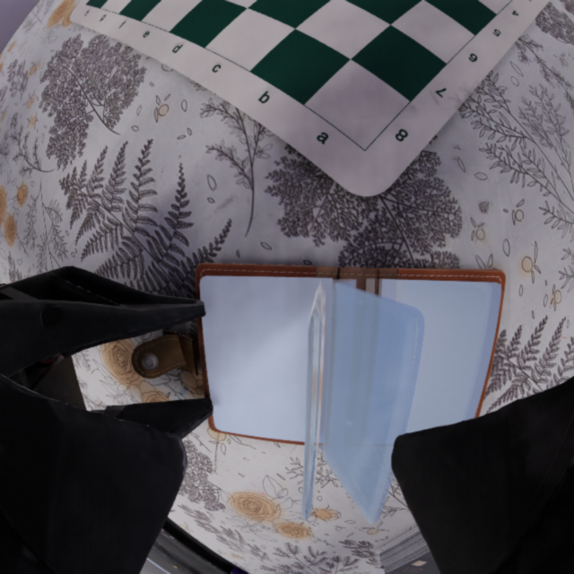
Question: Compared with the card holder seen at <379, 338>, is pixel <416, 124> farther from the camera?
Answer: Yes.

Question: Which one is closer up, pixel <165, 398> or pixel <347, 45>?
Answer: Pixel <347, 45>.

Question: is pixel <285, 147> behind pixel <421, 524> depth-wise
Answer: Yes.

